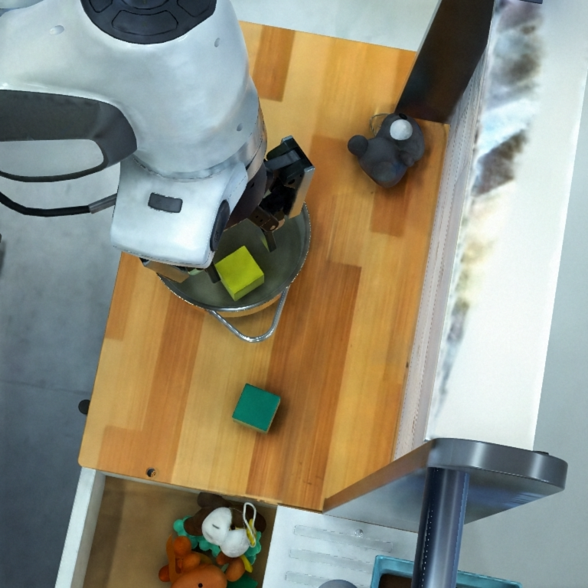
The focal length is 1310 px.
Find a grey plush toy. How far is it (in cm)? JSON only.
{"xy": [391, 155], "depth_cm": 106.9}
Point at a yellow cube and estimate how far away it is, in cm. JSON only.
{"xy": [234, 275], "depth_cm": 104.3}
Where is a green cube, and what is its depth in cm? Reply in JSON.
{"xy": [250, 413], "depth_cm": 102.3}
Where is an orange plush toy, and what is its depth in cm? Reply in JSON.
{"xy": [181, 566], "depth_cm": 107.6}
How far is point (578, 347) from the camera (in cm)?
165.6
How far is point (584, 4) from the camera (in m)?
0.63
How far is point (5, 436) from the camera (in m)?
1.62
